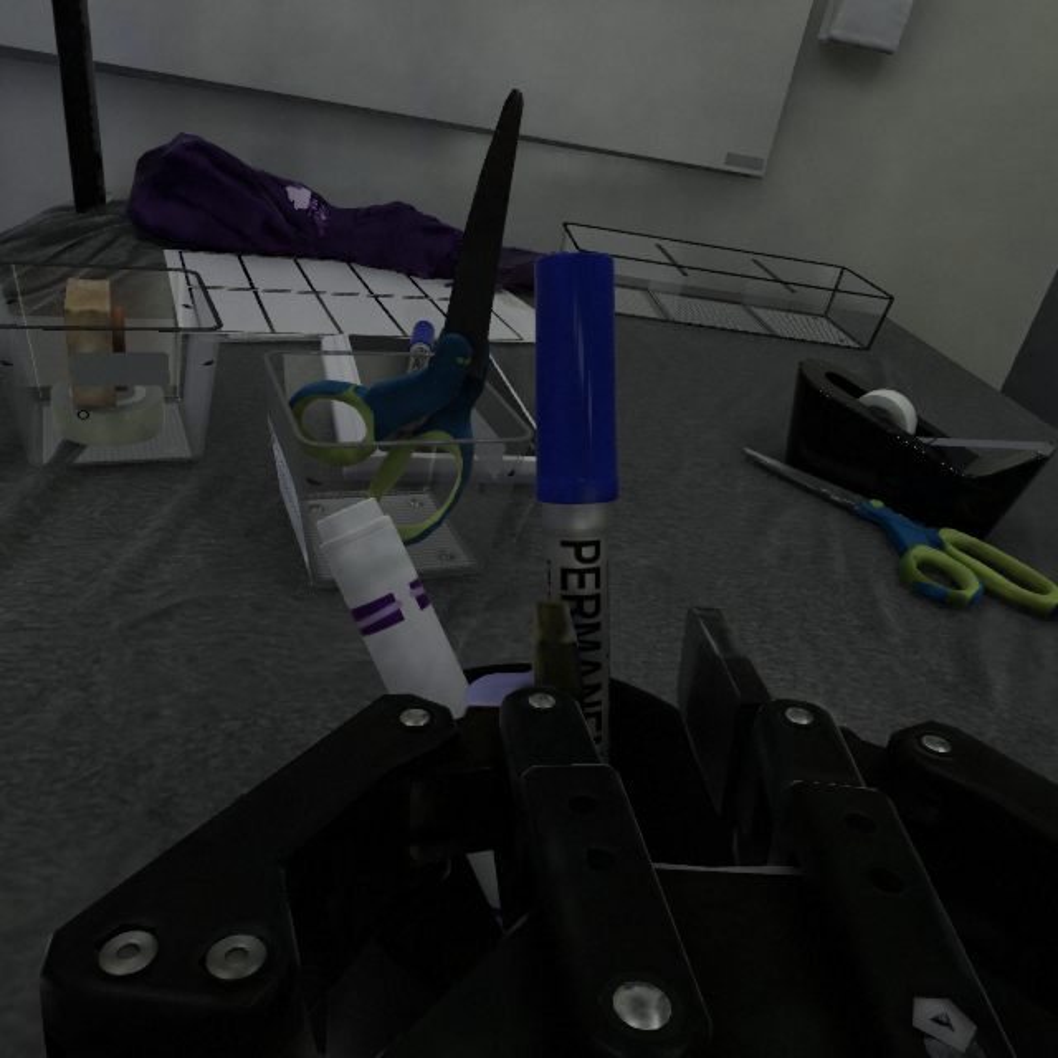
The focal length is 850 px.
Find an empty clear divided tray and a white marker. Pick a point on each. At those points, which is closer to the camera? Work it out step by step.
Empty clear divided tray: pixel (814, 288), depth ≈ 83.3 cm
White marker: pixel (389, 619), depth ≈ 15.7 cm
Depths: 15.7 < 83.3
Closer to the camera: white marker
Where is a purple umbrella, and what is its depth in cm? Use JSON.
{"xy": [281, 215], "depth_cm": 78.7}
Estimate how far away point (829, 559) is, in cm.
47.7
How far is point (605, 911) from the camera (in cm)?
8.0
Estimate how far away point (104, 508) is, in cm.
39.8
